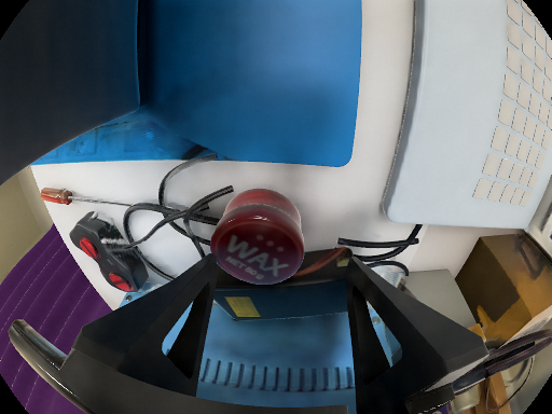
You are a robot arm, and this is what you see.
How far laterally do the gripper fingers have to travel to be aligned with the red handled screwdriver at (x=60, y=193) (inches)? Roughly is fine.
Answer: My estimate is 8in left.
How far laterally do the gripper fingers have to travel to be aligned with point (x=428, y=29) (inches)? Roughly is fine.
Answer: My estimate is 3in right.
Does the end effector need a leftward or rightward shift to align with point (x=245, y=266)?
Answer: Easy: left.
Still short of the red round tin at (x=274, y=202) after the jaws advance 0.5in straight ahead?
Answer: Yep.
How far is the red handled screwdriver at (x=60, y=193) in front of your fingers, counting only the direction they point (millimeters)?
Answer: Something like 41mm.
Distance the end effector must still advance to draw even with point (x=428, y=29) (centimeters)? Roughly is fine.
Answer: About 2cm along the axis.
